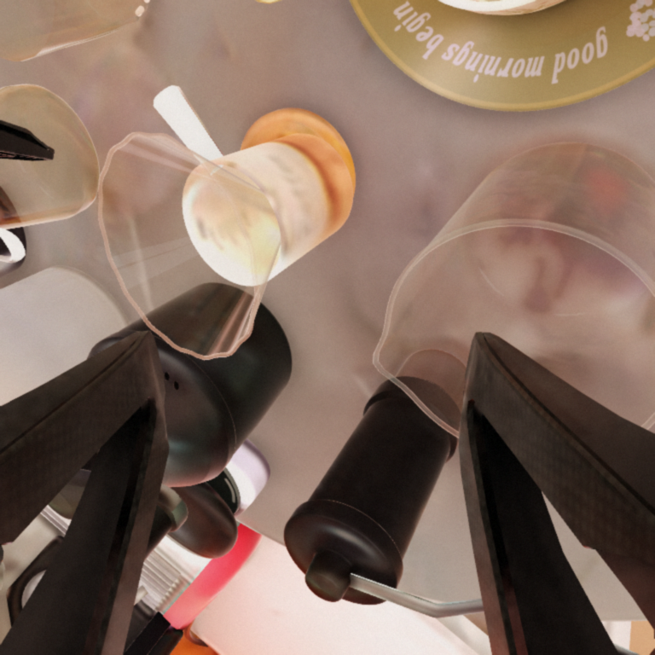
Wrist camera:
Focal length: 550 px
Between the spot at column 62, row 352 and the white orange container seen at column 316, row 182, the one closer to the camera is the white orange container seen at column 316, row 182.
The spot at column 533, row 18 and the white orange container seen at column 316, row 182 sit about 11 cm from each other.
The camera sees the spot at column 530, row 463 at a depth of 7 cm.
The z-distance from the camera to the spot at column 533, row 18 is 23 cm.
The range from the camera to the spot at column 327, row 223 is 28 cm.
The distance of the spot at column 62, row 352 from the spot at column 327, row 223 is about 25 cm.
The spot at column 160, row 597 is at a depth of 63 cm.
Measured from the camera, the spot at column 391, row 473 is 26 cm away.
